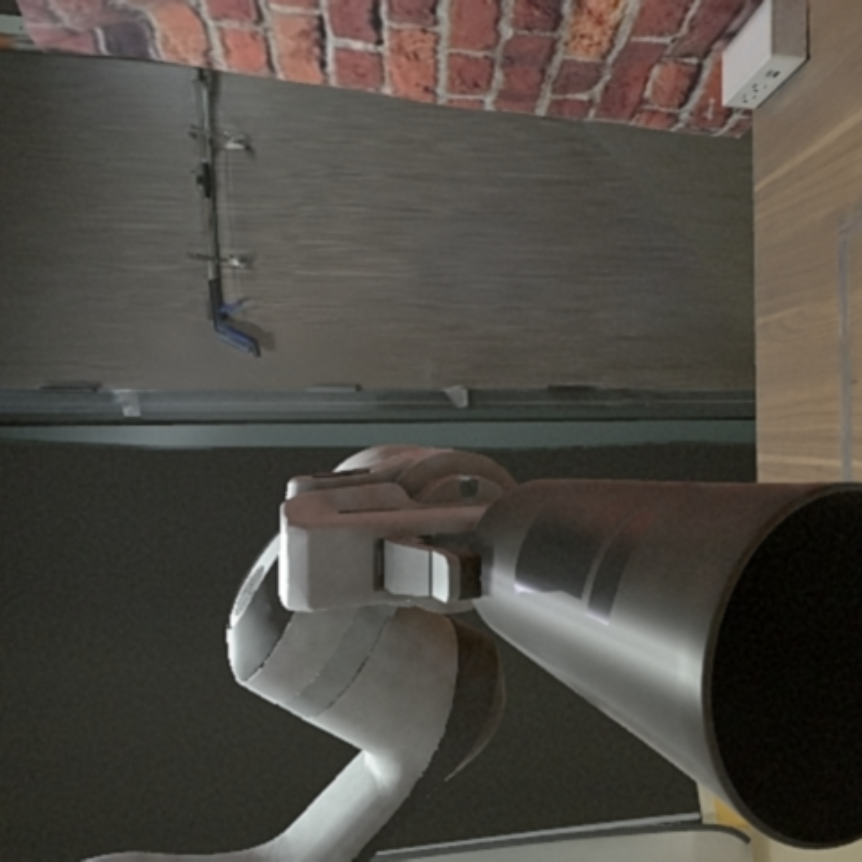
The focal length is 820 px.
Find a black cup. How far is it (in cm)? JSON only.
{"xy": [826, 737], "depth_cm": 24.1}
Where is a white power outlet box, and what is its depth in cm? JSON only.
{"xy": [747, 70], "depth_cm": 94.8}
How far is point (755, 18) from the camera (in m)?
0.931
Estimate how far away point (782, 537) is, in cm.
26.7
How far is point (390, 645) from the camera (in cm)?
48.1
